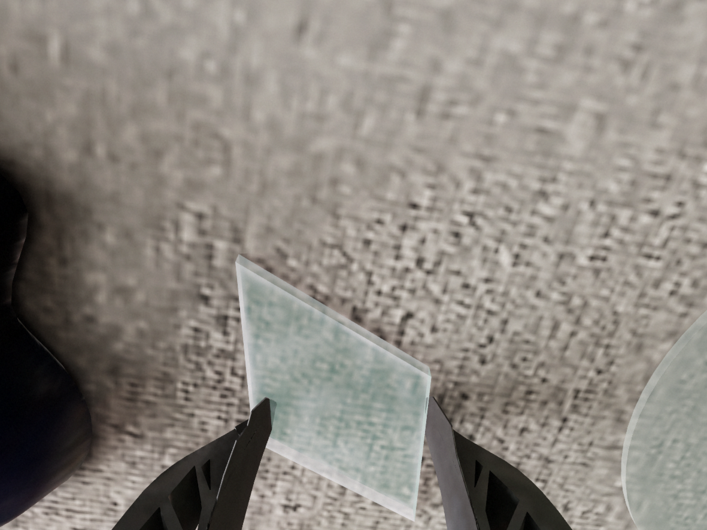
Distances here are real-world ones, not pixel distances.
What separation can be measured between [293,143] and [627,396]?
0.118 metres

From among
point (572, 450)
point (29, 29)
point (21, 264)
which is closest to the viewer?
point (29, 29)

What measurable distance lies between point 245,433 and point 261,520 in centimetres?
6.2

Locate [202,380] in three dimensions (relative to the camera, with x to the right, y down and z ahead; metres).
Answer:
(-0.043, 0.033, 0.151)

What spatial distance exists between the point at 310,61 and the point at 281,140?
0.019 meters

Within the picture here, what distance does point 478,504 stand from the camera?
0.112 m

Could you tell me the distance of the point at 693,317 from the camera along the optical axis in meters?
0.144

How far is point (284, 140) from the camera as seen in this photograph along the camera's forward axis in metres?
0.123

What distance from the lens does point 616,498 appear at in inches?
6.82

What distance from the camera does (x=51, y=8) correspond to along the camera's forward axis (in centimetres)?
11.1

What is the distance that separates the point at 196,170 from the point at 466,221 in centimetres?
6.6

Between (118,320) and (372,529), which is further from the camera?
(372,529)

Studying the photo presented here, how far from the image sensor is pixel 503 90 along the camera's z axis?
119mm

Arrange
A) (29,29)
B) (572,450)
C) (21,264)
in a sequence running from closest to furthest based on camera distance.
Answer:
(29,29) → (21,264) → (572,450)

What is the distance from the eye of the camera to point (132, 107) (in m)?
0.119

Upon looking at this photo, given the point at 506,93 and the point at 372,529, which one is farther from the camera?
the point at 372,529

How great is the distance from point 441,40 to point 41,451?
14.1 centimetres

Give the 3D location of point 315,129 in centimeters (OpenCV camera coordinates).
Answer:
(-0.9, -3.1, 12.2)

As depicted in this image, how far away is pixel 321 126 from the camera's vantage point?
0.122m

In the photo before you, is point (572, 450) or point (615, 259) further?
point (572, 450)

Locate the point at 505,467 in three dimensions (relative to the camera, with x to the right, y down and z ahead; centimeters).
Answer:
(3.5, 4.7, 12.4)

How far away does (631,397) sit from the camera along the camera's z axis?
0.511 feet

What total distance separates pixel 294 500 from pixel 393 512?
32 millimetres
